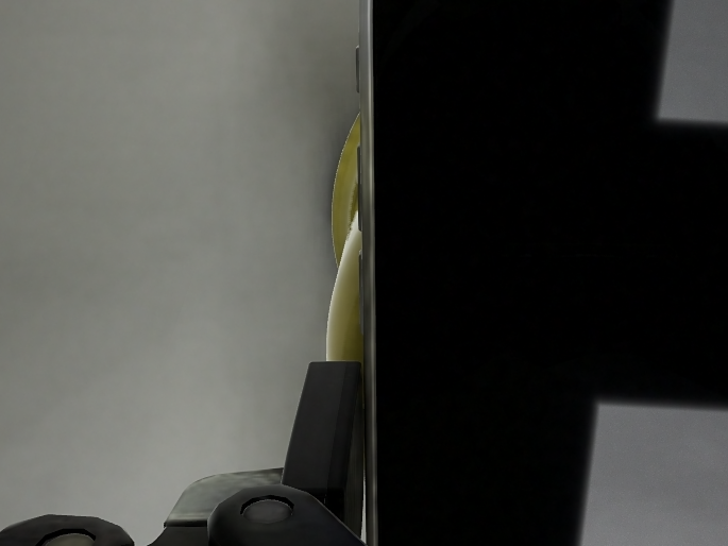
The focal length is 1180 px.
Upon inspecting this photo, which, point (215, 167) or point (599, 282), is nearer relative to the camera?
point (599, 282)

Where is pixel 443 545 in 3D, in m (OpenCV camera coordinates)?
(0.011, 0.037, 0.160)

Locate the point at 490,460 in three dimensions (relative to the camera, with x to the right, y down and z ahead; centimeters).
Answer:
(1.7, 2.5, 15.6)

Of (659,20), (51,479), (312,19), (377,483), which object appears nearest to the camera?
(659,20)

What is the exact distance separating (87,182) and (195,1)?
0.046 m

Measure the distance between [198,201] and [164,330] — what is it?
0.032 metres

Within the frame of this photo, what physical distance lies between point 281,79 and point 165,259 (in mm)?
49

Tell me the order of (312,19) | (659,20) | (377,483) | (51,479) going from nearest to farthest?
(659,20) → (377,483) → (312,19) → (51,479)

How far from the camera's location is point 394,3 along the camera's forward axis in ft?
0.446

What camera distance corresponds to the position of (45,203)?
262 millimetres

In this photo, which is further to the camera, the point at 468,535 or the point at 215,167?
the point at 215,167

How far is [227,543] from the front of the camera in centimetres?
11.4

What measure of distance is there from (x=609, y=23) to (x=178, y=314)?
0.156m

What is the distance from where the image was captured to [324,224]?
26.1cm

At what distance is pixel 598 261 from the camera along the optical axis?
145 millimetres

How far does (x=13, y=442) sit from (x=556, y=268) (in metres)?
0.178

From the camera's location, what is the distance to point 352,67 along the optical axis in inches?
9.78

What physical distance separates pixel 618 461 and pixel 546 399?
13 millimetres

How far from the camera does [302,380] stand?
0.274 meters

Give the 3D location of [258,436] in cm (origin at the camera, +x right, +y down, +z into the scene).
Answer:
(-2.5, 3.8, 27.9)

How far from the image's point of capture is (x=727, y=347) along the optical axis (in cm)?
14.8

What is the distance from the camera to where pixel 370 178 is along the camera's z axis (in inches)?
5.64

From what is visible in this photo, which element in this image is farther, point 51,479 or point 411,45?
point 51,479
